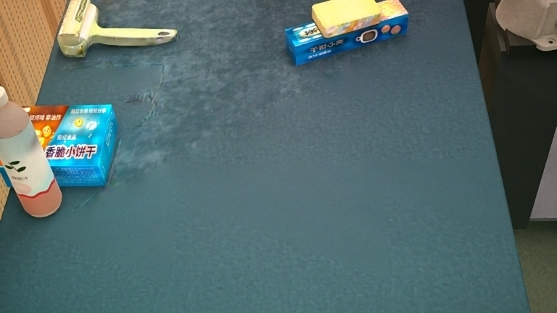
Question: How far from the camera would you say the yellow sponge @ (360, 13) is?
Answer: From the look of it, the yellow sponge @ (360, 13) is 144 centimeters from the camera.

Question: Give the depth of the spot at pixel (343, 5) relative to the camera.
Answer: The camera is separated from the spot at pixel (343, 5) by 145 centimeters.

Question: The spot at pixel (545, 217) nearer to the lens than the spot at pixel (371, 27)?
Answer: no

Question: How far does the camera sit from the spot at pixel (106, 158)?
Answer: Measured from the camera, the spot at pixel (106, 158) is 131 centimeters away.

